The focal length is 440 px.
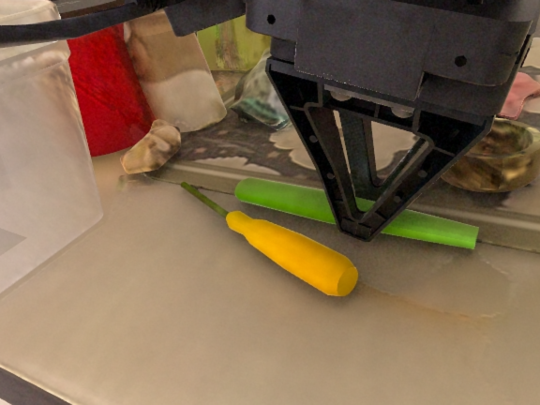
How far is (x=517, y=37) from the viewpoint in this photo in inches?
3.44

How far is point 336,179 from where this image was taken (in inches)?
6.88

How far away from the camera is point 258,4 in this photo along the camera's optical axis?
10.8 cm

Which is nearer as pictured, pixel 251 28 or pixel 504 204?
pixel 251 28

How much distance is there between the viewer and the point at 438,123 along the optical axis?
0.134 metres

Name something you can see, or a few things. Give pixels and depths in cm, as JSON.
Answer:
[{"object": "green bar", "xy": [279, 194], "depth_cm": 20.2}]

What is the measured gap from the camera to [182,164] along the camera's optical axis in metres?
0.264

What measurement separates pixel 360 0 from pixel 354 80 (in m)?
0.018

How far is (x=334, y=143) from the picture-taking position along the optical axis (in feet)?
0.527

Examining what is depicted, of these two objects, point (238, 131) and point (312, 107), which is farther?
point (238, 131)

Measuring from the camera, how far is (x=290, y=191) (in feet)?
0.660

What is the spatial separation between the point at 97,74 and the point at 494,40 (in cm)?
23.7

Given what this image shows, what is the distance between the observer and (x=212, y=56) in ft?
1.412

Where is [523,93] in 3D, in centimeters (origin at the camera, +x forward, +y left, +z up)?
(27.6, -15.6, 6.7)

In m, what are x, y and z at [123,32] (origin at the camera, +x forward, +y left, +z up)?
(0.268, 0.090, 0.104)

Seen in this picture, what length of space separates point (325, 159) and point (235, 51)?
280mm

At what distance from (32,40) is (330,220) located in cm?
12.7

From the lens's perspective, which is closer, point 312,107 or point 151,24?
point 312,107
